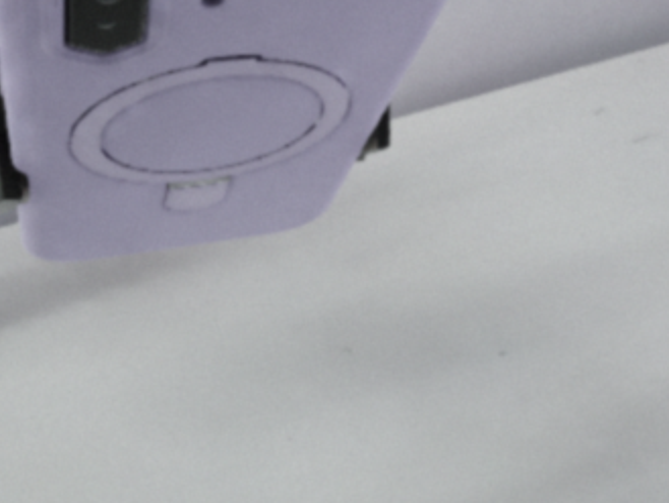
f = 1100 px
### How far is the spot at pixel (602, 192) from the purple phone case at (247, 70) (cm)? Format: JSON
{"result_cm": 53.4}

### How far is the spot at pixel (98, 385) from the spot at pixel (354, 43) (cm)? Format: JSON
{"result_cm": 46.3}

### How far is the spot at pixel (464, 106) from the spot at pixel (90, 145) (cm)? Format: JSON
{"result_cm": 67.3}

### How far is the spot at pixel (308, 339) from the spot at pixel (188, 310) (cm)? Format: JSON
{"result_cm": 9.3}

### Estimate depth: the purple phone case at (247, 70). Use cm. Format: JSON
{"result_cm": 20.4}

